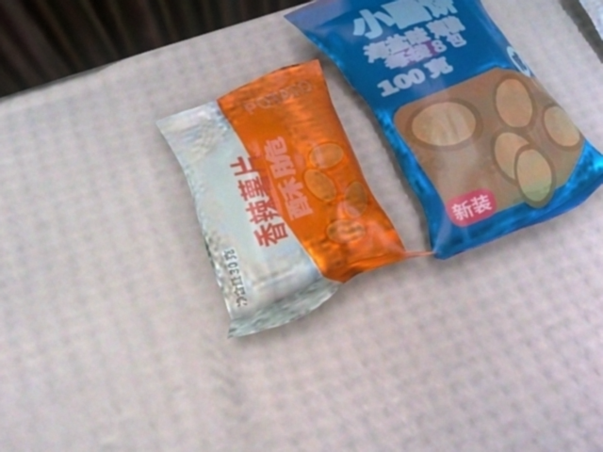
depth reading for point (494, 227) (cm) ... 23
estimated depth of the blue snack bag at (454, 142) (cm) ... 23
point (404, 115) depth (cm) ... 24
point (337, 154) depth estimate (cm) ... 24
